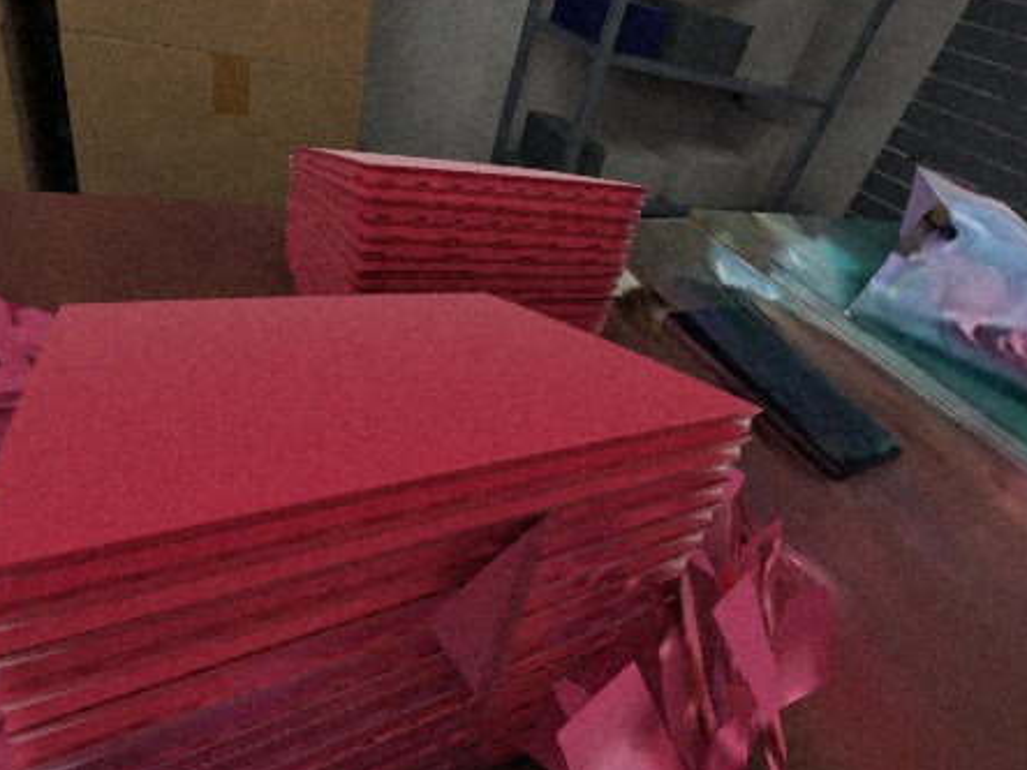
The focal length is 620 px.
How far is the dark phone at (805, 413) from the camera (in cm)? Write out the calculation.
Physical size ≈ 15.7 cm
Edge pixels: (678, 312), (875, 469)
Size in pixels = √((875 − 678)² + (469 − 312)²) = 252 px
Distance from the camera = focal length × physical size / size in pixels = 620 × 15.7 / 252 = 38.6 cm
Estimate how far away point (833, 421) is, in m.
0.38
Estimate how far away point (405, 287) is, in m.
0.27
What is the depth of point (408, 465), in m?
0.10
